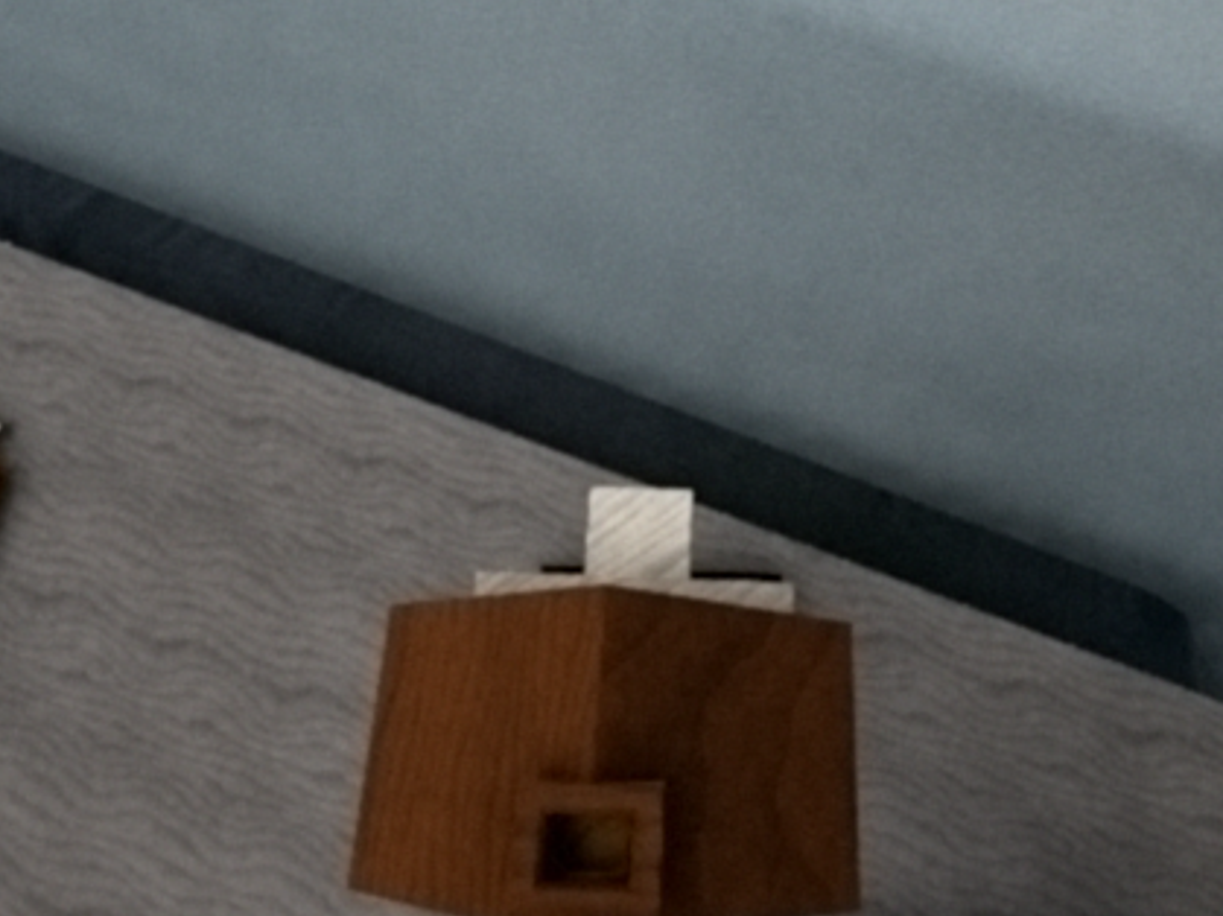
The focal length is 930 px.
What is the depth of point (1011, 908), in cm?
38.5
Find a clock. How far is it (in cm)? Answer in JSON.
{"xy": [561, 754], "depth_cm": 14.8}
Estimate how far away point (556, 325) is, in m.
0.586
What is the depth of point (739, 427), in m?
0.610
